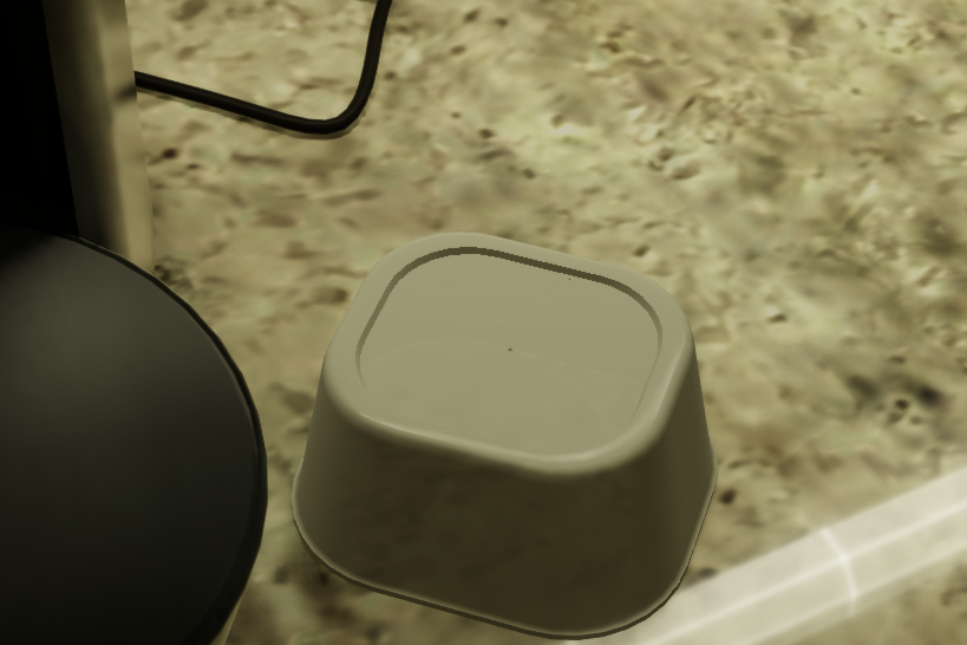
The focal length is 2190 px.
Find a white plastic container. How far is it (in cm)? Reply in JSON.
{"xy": [546, 456], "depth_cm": 44.7}
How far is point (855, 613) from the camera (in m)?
0.48
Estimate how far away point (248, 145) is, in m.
0.58
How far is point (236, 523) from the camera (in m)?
0.37
